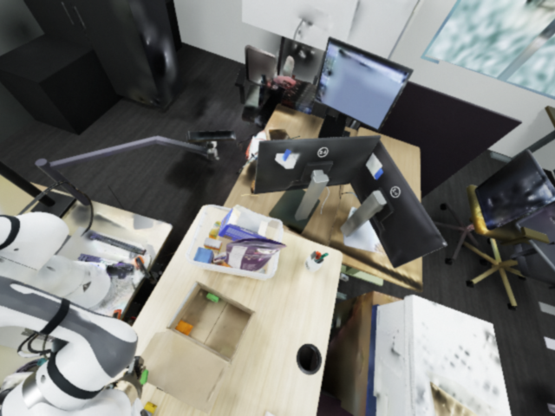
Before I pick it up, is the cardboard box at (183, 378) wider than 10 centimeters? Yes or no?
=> yes
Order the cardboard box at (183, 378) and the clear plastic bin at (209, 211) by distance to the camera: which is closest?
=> the cardboard box
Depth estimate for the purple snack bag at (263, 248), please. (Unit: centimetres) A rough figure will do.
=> 76 centimeters
